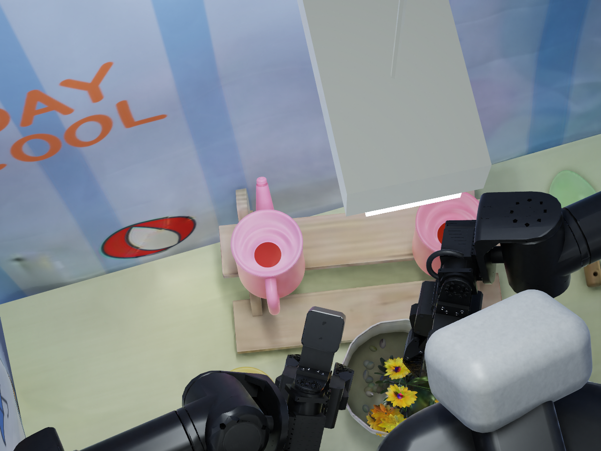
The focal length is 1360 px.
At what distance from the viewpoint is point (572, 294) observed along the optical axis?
2091mm

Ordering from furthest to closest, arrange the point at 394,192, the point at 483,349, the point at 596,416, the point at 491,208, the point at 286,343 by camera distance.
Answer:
1. the point at 286,343
2. the point at 491,208
3. the point at 596,416
4. the point at 483,349
5. the point at 394,192

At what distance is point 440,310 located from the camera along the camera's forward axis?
5.385ft

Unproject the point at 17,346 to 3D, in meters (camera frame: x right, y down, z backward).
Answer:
(-0.434, 0.186, -2.086)

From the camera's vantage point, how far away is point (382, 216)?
1987 millimetres

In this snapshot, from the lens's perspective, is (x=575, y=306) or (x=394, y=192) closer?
(x=394, y=192)

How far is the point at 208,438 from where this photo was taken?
60.02 inches

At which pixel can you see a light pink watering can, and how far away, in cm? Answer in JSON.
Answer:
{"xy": [256, 239], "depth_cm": 186.4}

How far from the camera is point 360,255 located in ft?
6.472

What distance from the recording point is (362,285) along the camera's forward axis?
6.894 ft

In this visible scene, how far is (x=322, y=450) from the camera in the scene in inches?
80.02

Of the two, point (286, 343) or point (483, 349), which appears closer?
point (483, 349)

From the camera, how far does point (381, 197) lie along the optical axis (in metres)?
0.741

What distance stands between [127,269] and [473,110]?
1.434 metres

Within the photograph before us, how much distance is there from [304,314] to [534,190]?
418 mm

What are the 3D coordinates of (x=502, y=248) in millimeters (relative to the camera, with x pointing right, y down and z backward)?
(237, 27, -1598)

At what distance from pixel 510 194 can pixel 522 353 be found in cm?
31.9

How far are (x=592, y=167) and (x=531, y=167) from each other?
0.095 meters
